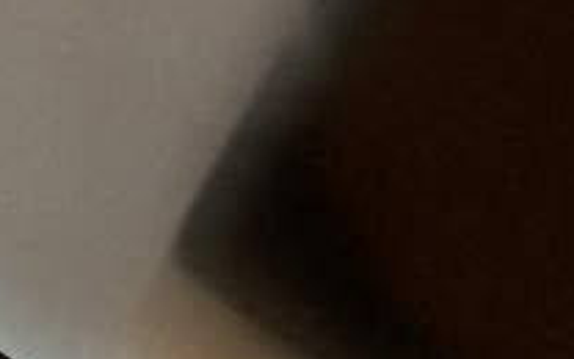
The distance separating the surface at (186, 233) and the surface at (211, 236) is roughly 0.02 m.
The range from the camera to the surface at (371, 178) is 3.47 m.
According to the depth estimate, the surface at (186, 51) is 3.33 m from the camera.
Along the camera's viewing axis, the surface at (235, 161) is 3.38 m out.
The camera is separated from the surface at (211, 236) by 3.38 m.
